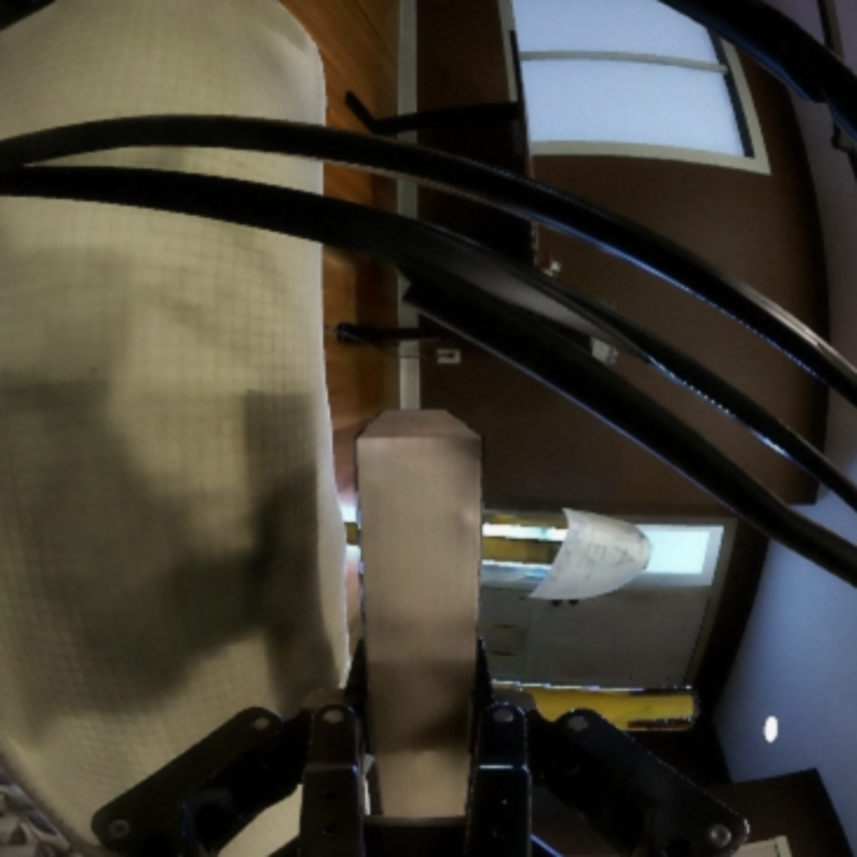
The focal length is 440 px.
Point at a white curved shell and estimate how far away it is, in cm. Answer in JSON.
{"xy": [598, 544], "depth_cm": 88.1}
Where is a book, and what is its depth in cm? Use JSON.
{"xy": [420, 516], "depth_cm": 10.2}
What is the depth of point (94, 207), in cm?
10.1
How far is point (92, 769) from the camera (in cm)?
11.7
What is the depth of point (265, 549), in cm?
16.8
